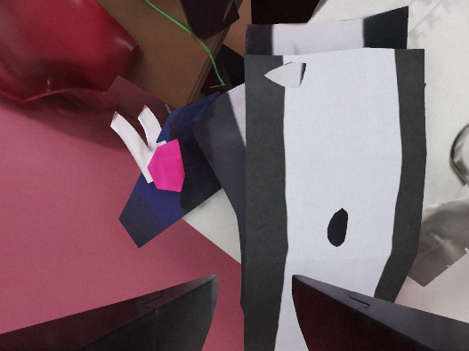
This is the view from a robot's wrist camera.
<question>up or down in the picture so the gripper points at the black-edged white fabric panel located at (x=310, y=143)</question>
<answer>up</answer>
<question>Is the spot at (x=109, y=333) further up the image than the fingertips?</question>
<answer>no</answer>
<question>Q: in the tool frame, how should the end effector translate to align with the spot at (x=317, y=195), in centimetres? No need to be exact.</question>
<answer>3cm right / 4cm up</answer>
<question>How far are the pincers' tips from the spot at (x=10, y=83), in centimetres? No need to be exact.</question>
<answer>33cm</answer>
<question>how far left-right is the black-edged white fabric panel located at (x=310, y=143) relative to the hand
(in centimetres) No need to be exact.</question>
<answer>3cm right</answer>
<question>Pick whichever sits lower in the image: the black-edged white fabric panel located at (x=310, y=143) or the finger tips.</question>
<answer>the finger tips</answer>
